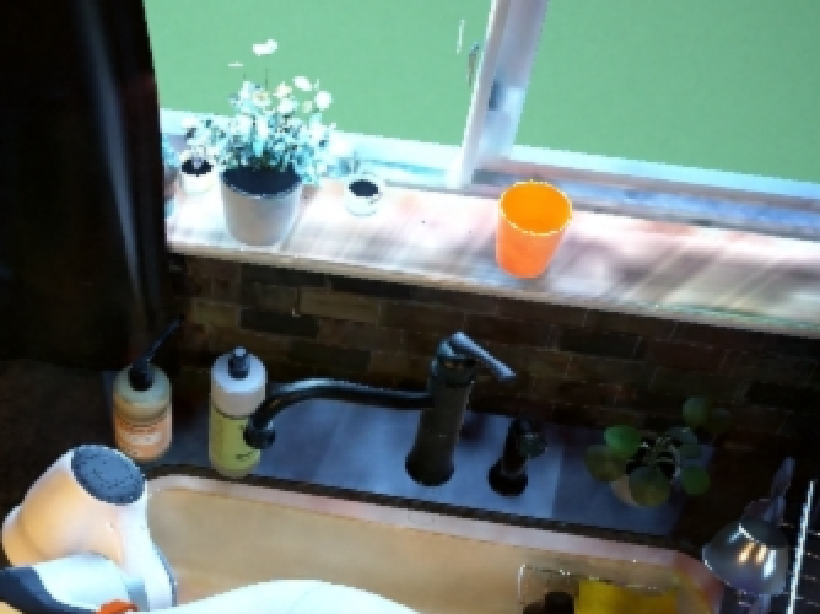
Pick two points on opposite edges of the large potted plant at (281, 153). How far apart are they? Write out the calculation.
Physical size ≈ 12.6 cm
Edges: (218, 181), (328, 133)
Size in pixels = √((328 - 218)² + (181 - 133)²) = 120 px
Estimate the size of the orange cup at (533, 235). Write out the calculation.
Physical size ≈ 10.2 cm
Edges: (533, 181), (533, 277)
Size in pixels = 277 - 181 = 96 px
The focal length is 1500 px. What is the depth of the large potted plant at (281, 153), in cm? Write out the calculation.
Distance = focal length × physical size / size in pixels = 1500 × 12.6 / 120 = 157.5 cm
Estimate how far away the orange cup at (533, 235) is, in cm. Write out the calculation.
Distance = focal length × physical size / size in pixels = 1500 × 10.2 / 96 = 159.4 cm
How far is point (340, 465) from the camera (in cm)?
180.6
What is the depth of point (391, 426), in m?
1.84
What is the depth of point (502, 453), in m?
1.82
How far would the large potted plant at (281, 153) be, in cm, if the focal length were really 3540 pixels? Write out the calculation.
Distance = focal length × physical size / size in pixels = 3540 × 12.6 / 120 = 371.7 cm
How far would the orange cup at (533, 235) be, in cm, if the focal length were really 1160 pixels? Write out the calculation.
Distance = focal length × physical size / size in pixels = 1160 × 10.2 / 96 = 123.2 cm
